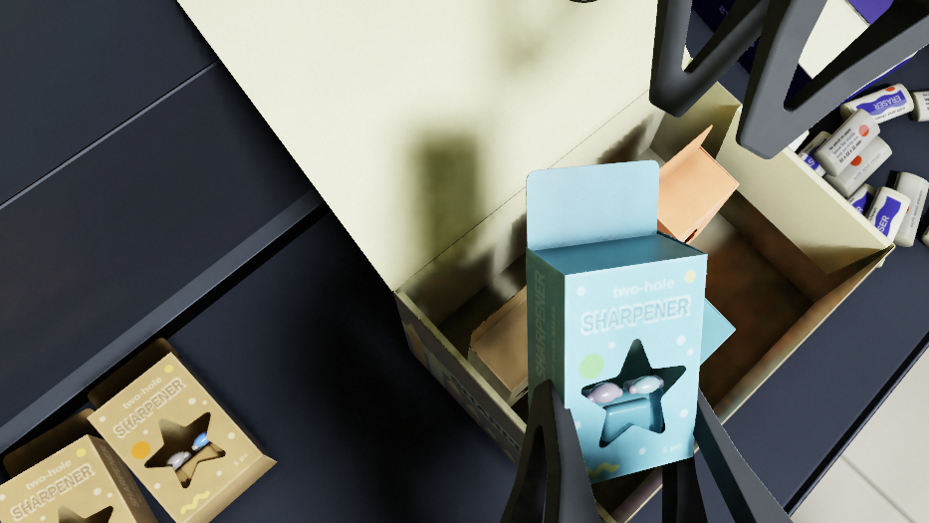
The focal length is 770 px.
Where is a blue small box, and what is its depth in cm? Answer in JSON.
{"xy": [587, 330], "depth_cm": 23.8}
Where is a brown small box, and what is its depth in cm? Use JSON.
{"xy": [196, 484], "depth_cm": 38.9}
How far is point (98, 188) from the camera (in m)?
0.338
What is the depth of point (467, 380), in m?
0.367
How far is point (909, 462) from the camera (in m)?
1.565
